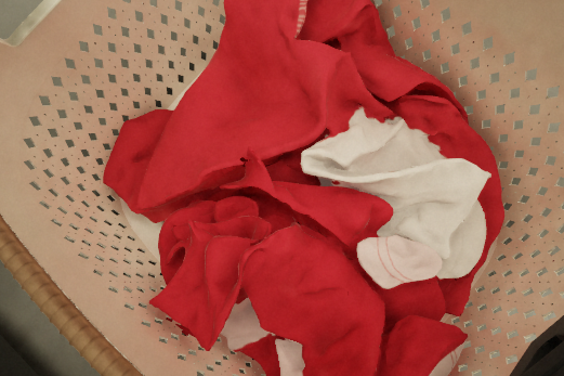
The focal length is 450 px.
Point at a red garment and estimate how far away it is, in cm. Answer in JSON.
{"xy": [247, 260], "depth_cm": 21.1}
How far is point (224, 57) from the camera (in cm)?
28.2
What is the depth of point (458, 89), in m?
0.256
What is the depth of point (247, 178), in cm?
24.9
